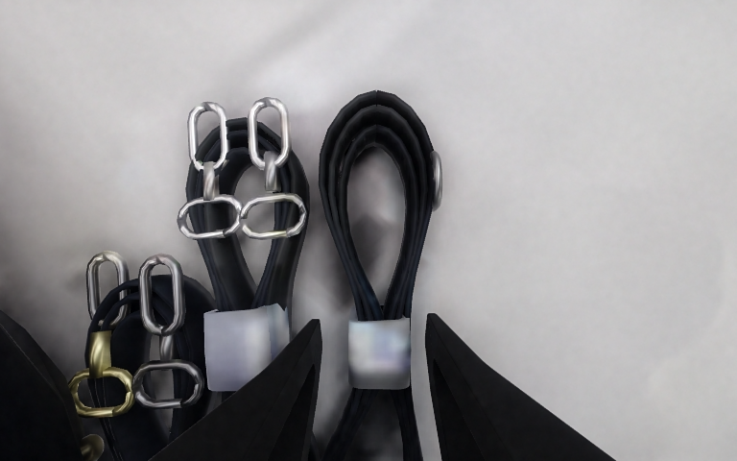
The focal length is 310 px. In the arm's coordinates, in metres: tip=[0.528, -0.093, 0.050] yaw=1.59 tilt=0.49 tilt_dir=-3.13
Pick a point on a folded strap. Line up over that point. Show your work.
Folded strap: pixel (406, 142)
Spot straight below the gripper: (372, 314)
Offset right in the picture ~ 0.012 m
Offset up in the picture ~ 0.069 m
Picture right, in the arm's axes = (cos(yaw), sin(yaw)) = (cos(1.59), sin(1.59)) = (-0.019, 1.000)
Picture up, in the arm's axes = (-sin(yaw), cos(yaw)) = (-1.000, -0.019)
Move = offset right * picture right + offset up * picture up = 0.012 * (-0.019, 1.000) + 0.069 * (-1.000, -0.019) = (-0.069, 0.011) m
New position = tip + move = (0.528, -0.093) + (-0.069, 0.011) = (0.459, -0.082) m
Length of the move = sqrt((-0.069)**2 + 0.011**2) = 0.070 m
Lined up to begin with (within 0.02 m)? 0.070 >= 0.02, so no
